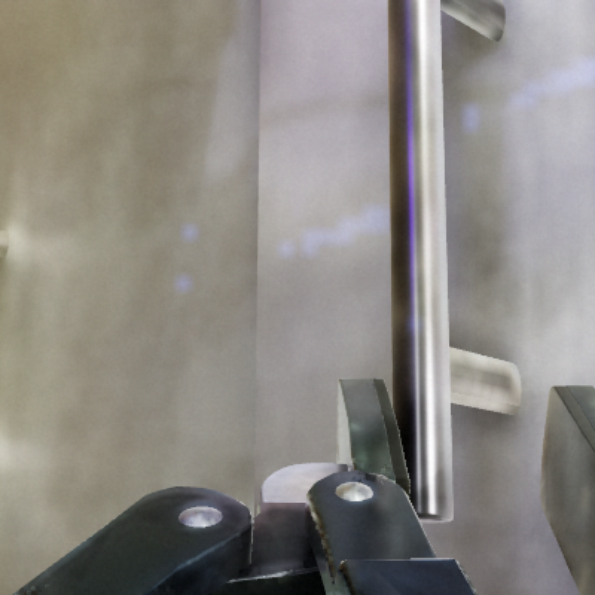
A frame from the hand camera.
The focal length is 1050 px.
What's the along-axis gap between the gripper tips and the surface at (455,351)? Report lengths in inches.
0.6 inches.

From the tips of the fingers, how far is it to the surface at (198,217)? Report lengths in inches.
5.7 inches.

Work out where to send the fingers, relative to themselves, to reach the surface at (326,15). Report lengths in inches.
0.7 inches left, 2.4 inches up, 4.4 inches forward.

